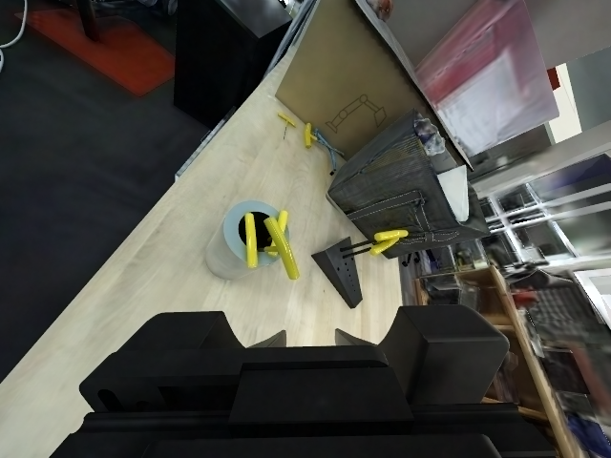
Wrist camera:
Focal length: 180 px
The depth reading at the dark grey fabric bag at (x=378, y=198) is 54.5 cm.
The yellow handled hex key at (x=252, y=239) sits 23.5 cm from the camera.
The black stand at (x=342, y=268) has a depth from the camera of 50.7 cm.
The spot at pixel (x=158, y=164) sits 116.0 cm from the camera.
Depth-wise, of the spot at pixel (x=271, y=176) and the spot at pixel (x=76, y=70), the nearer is the spot at pixel (x=271, y=176).
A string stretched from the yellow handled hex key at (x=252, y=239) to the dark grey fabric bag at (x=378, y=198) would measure 44.0 cm.
